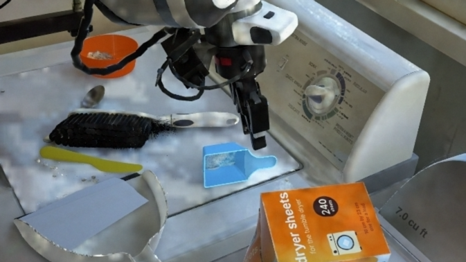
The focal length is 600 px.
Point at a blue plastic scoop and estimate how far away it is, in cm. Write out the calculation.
Position in the image: (232, 171)
Edges: (203, 167), (274, 156)
Span in the image = sqrt((274 - 203)^2 + (167 - 156)^2) = 72 px
Physical span: about 12.0 cm
Depth = focal length * physical span / span in the image = 600 * 12.0 / 72 = 100.0 cm
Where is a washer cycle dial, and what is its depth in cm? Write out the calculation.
Position in the image: (320, 92)
Edges: (308, 102), (338, 87)
Span in the image = sqrt((338 - 308)^2 + (102 - 87)^2) = 34 px
Physical span: about 5.9 cm
Depth = focal length * physical span / span in the image = 600 * 5.9 / 34 = 104.1 cm
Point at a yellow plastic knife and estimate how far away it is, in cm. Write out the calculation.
Position in the image: (65, 154)
Edges: (39, 151), (137, 171)
Span in the image = sqrt((137 - 39)^2 + (171 - 151)^2) = 100 px
Physical span: about 16.9 cm
Depth = focal length * physical span / span in the image = 600 * 16.9 / 100 = 101.4 cm
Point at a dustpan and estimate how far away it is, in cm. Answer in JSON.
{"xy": [138, 233], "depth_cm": 86.1}
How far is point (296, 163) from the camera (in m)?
1.031
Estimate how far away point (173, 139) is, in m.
1.044
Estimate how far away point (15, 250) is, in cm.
83.1
